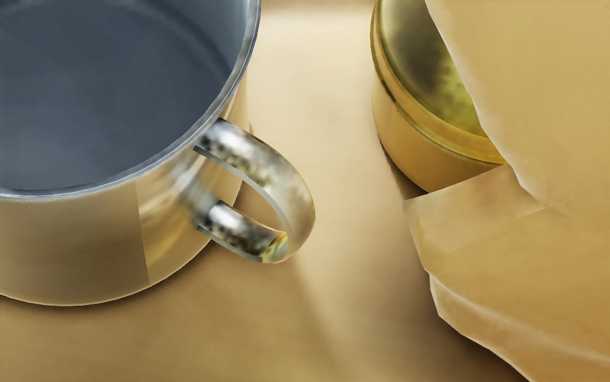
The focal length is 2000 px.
Query: what depth is the point at (330, 169) at
[A] 27.7 centimeters
[B] 100.3 centimeters
[C] 52.7 centimeters
Result: [C] 52.7 centimeters
Query: Depth of the point at (145, 120) from the viewer?
[A] 21.5 centimeters
[B] 33.7 centimeters
[C] 52.8 centimeters
[D] 13.7 centimeters
Result: [C] 52.8 centimeters
Query: depth from camera for the point at (428, 58)
[A] 72.9 centimeters
[B] 48.3 centimeters
[C] 32.0 centimeters
[D] 21.2 centimeters
Result: [B] 48.3 centimeters
